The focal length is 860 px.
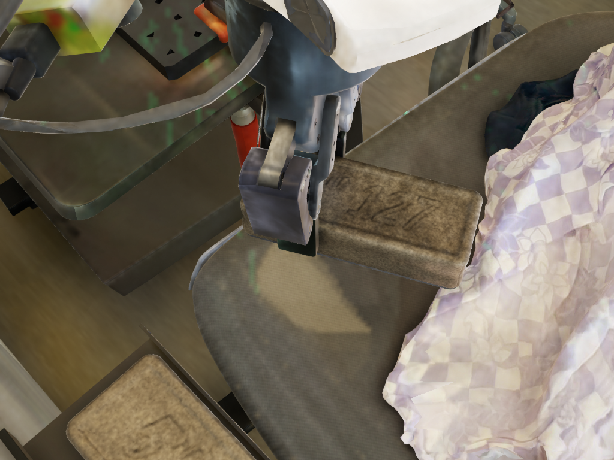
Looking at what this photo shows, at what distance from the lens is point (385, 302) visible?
570 mm

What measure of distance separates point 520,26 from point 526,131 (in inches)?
43.28

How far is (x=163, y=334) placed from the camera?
140.7 cm

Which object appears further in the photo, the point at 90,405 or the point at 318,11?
the point at 90,405

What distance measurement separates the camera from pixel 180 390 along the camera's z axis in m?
0.363

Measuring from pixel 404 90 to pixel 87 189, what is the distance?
112.1 centimetres

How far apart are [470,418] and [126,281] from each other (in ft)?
2.977

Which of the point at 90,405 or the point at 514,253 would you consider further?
the point at 514,253

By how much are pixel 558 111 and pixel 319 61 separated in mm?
274

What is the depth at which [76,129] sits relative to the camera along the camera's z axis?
0.313 meters

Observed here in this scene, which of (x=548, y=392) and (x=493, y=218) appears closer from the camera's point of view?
(x=548, y=392)

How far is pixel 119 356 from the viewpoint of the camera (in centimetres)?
139.3

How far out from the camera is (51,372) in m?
1.389

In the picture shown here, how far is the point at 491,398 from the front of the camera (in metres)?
0.526

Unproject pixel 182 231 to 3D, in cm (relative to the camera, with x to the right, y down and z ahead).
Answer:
(-19.4, 0.2, 133.7)

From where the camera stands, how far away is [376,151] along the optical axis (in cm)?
62.5

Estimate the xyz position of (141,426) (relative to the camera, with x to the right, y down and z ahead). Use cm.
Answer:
(-6.9, 8.2, 35.8)
